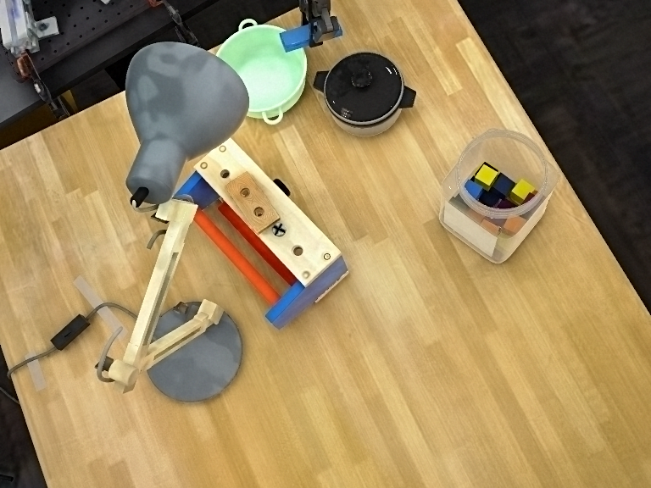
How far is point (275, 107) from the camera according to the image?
1.234 meters

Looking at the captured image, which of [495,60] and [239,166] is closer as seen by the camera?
[239,166]

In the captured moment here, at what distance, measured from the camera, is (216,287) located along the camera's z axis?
122.2cm

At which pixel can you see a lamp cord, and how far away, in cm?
(75, 325), 121.5 cm

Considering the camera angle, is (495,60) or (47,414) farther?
(495,60)

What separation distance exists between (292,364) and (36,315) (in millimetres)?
422

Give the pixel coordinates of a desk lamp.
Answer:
(182, 97)

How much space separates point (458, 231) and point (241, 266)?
324 millimetres

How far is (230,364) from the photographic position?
1.176 m

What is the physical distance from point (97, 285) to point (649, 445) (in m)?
0.855

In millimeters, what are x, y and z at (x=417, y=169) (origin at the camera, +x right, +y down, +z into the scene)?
(145, -117, 1234)

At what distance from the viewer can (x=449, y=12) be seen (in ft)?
4.274

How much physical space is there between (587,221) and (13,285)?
2.979 ft

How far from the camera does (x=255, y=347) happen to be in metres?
1.188

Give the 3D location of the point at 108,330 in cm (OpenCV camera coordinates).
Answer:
(-33.9, 13.6, 122.5)

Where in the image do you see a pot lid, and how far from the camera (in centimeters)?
[350,95], 120.4 centimeters

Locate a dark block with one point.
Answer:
[502,185]

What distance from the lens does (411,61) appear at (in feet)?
4.221

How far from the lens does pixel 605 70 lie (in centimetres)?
205.0

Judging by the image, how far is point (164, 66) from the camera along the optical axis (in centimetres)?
87.5

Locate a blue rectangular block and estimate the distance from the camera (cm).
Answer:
[298, 36], 122.8 cm

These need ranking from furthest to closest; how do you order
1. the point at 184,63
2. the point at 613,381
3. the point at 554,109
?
the point at 554,109
the point at 613,381
the point at 184,63
